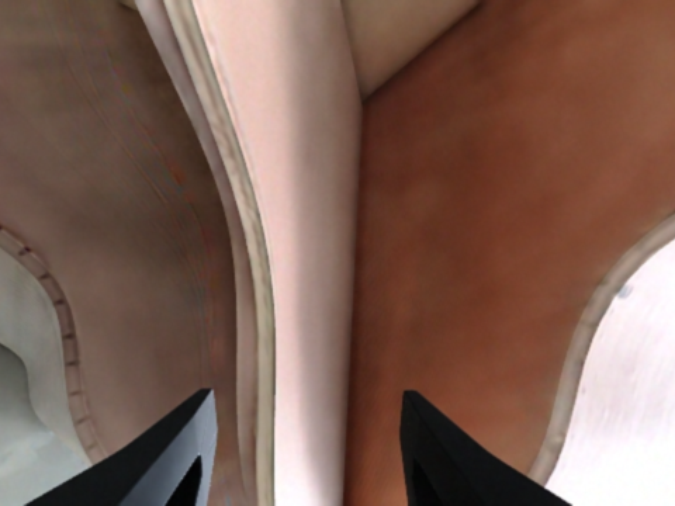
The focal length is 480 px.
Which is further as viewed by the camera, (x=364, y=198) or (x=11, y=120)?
(x=364, y=198)

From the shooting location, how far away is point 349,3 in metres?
0.37

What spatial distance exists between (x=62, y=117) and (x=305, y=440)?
27.9 cm

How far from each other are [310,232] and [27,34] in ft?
0.87

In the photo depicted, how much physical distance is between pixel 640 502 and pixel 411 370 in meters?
0.15

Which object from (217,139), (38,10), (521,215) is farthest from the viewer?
(38,10)

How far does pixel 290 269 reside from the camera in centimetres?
22.5

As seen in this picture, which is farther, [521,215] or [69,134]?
[69,134]

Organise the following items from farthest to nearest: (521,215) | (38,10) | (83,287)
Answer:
(38,10) > (83,287) > (521,215)

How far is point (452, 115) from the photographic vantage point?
365 millimetres

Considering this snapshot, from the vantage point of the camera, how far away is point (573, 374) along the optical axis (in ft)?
0.80

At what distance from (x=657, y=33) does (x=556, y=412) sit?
0.643 ft

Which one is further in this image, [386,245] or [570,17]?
[386,245]

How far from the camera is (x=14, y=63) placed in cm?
32.1

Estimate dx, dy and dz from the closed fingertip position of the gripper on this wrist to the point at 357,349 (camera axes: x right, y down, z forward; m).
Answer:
(0.023, 0.042, 0.280)

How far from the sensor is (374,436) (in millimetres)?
351

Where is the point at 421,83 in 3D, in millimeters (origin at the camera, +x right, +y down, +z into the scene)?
(70, -143, 408)

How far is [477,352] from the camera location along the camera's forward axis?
0.29m

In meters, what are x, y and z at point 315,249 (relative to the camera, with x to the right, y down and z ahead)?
(-0.013, -0.002, 0.276)

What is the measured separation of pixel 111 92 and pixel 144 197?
0.09 meters

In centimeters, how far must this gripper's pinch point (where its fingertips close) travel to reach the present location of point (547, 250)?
20.3

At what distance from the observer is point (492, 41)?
1.140 ft

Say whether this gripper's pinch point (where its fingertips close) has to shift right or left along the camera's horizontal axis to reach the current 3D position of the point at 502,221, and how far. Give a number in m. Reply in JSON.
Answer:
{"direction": "right", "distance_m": 0.108}

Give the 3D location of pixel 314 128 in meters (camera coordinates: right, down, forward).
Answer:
(-0.014, -0.071, 0.274)

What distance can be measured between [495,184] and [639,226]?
94 mm

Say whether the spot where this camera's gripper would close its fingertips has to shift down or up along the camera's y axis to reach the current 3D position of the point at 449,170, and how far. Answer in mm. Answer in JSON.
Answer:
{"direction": "up", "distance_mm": 97}

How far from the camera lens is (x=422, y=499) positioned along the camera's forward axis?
9.7 centimetres
